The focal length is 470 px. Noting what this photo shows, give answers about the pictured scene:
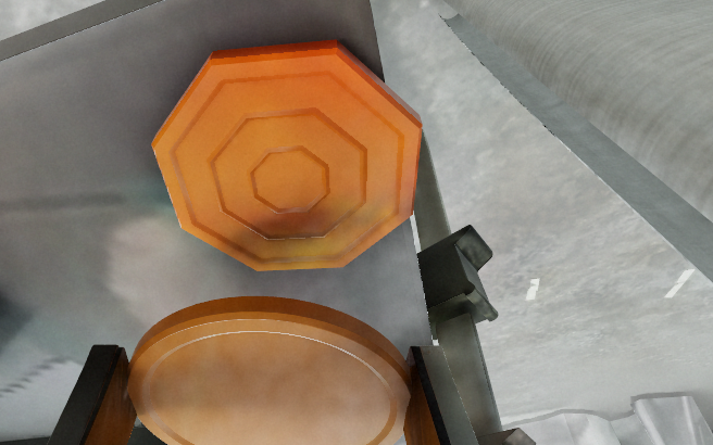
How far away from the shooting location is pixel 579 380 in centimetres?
184.2

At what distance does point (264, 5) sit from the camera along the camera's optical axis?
0.098 meters

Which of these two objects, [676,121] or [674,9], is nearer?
[676,121]

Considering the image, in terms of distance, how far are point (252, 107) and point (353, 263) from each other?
0.061 m

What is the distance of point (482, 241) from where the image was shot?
24.9 cm

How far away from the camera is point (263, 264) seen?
13.6 centimetres

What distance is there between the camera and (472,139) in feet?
3.668

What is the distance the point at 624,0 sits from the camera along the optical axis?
11.26 inches

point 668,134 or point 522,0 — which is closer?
point 668,134

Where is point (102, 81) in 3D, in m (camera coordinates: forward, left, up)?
(0.104, 0.058, 0.032)

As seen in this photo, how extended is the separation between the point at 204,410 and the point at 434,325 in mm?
145

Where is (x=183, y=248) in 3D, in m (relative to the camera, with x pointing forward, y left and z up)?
(0.138, 0.053, -0.008)

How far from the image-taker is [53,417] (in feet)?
0.670

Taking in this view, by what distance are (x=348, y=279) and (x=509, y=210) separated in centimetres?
117.3

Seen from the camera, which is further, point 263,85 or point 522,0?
point 522,0

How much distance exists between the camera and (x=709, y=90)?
17.4cm

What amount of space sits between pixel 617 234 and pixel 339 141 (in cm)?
139.8
